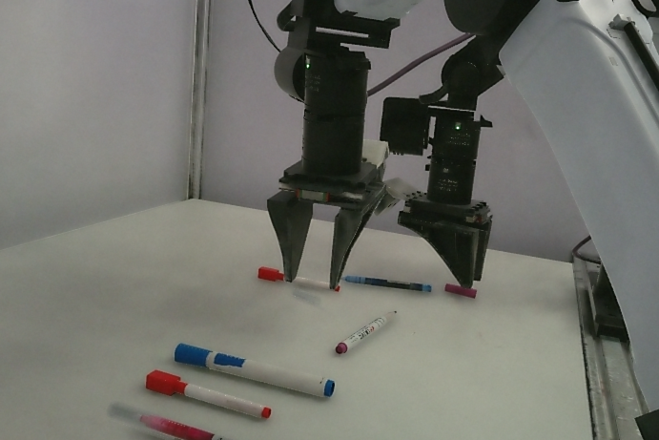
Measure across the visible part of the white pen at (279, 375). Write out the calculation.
True size ~ 11.5 cm
Edge pixels: (206, 357), (333, 389)
Apparent size = sqrt((333 - 206)**2 + (389 - 357)**2) = 131 px
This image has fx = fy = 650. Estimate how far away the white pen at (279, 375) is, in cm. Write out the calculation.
Depth = focal length * true size / apparent size = 650 * 11.5 / 131 = 57.1 cm
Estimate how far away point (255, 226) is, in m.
1.088
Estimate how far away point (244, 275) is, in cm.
83.2
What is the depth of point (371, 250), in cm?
102.1
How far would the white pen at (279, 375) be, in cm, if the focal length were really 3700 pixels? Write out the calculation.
Depth = focal length * true size / apparent size = 3700 * 11.5 / 131 = 324.8 cm
